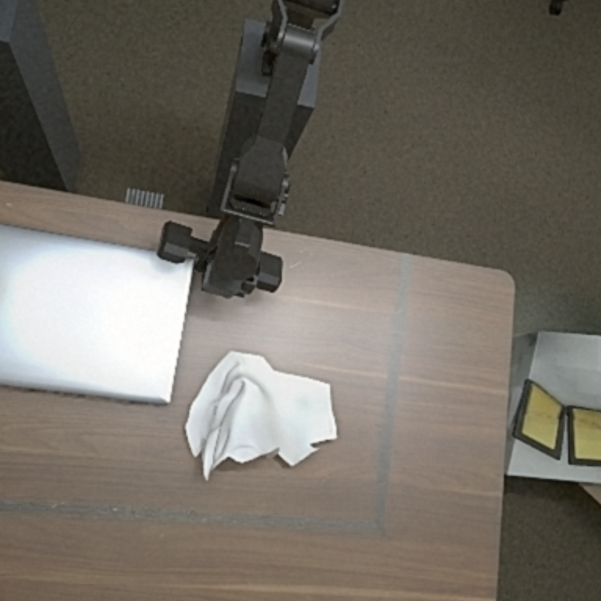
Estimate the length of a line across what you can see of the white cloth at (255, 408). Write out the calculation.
Physical span: about 22.7 cm
Opposite edges: (187, 421), (330, 395)
Span in the image = sqrt((330 - 187)^2 + (421 - 395)^2) = 145 px
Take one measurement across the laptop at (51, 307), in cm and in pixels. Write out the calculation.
Physical span: about 23.4 cm
Opposite edges: (37, 389), (64, 234)
Span in the image = sqrt((64 - 37)^2 + (389 - 234)^2) = 157 px
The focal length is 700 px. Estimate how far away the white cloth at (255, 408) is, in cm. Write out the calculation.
Distance from the camera = focal length * physical span / span in the image = 700 * 22.7 / 145 = 109.6 cm
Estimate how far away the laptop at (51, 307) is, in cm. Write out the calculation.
Distance from the camera = focal length * physical span / span in the image = 700 * 23.4 / 157 = 104.3 cm
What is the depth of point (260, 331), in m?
1.14
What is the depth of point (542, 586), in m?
2.10
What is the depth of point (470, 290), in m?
1.25
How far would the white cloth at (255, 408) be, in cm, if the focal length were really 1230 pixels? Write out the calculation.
Distance from the camera = focal length * physical span / span in the image = 1230 * 22.7 / 145 = 192.6 cm
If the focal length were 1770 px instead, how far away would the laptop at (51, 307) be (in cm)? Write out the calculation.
Distance from the camera = focal length * physical span / span in the image = 1770 * 23.4 / 157 = 263.8 cm
